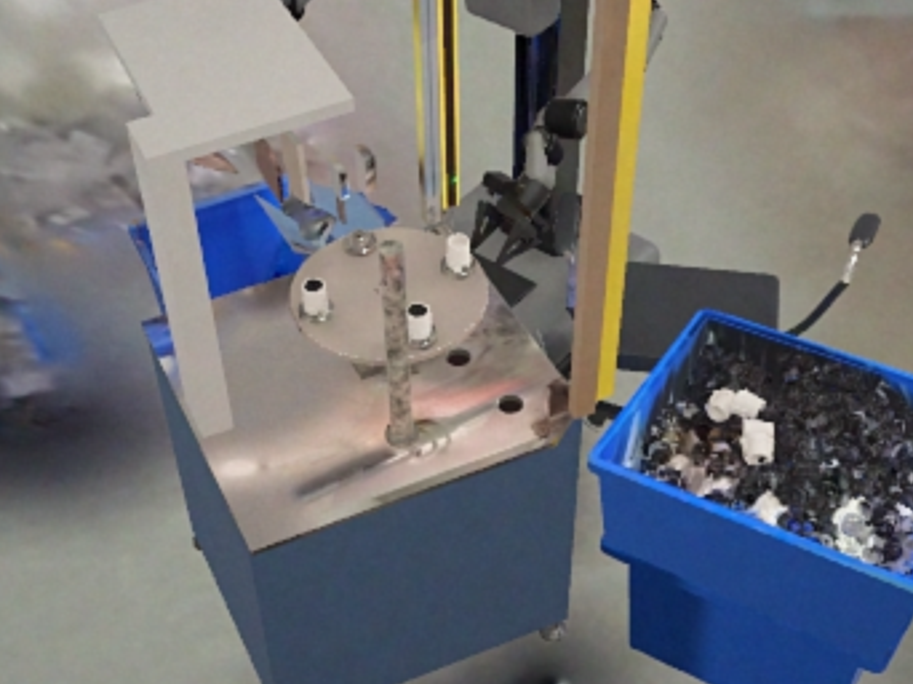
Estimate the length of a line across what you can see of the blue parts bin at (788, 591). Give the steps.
Actual span ≈ 44.6 cm
Edges: (731, 597), (840, 351)
Span in the image = √((840 - 731)² + (597 - 351)²) = 269 px
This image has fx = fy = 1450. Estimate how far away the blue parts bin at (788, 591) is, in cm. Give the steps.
Depth = focal length × actual span / span in the image = 1450 × 44.6 / 269 = 240.4 cm
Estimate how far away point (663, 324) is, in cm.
274.0
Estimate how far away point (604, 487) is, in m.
2.321
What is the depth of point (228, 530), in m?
2.312
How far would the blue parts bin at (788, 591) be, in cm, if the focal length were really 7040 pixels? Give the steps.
Depth = focal length × actual span / span in the image = 7040 × 44.6 / 269 = 1167.2 cm
